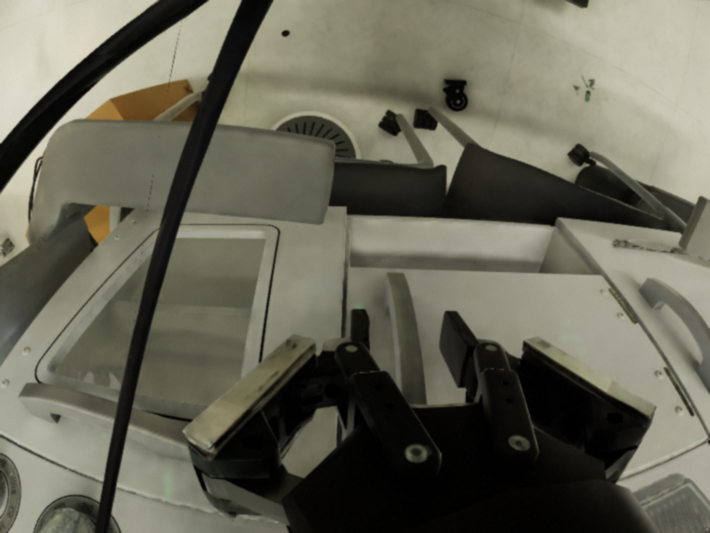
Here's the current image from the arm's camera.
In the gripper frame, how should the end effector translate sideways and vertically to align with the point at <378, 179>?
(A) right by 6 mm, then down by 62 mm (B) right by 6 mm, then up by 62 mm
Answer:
B
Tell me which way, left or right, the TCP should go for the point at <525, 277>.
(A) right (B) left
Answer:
A
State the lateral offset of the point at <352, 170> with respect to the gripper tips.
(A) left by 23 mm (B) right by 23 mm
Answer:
A
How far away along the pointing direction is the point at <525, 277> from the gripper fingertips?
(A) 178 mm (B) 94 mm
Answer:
B
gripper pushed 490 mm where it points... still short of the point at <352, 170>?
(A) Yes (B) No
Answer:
B
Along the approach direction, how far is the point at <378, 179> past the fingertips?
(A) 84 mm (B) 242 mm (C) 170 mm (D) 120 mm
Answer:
B
